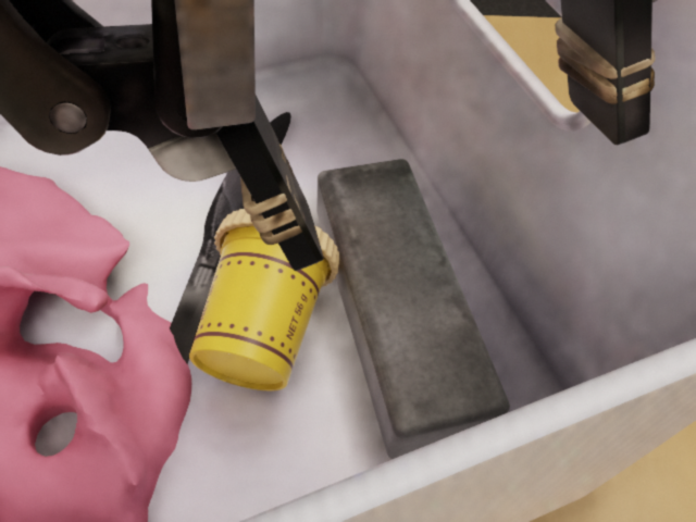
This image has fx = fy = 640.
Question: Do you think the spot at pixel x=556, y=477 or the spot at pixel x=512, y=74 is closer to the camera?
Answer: spot at pixel x=556, y=477

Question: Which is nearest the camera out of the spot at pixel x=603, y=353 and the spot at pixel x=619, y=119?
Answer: spot at pixel x=619, y=119

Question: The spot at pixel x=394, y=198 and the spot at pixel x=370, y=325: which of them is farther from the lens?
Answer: spot at pixel x=394, y=198

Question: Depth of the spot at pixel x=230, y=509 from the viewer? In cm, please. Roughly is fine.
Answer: 22

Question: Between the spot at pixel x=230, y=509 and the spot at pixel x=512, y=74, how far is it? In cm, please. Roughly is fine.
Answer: 18

